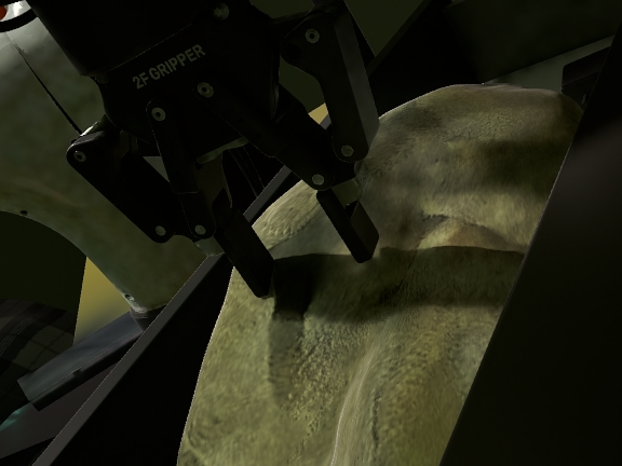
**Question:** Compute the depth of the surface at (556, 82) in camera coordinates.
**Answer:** 0.648 m

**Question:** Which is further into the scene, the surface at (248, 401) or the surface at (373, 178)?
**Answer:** the surface at (373, 178)

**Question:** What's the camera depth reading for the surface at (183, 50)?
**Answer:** 0.332 m

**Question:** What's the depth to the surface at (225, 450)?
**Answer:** 0.345 m

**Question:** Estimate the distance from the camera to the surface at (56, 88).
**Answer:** 0.624 m

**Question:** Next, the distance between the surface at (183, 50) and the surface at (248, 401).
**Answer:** 0.143 m

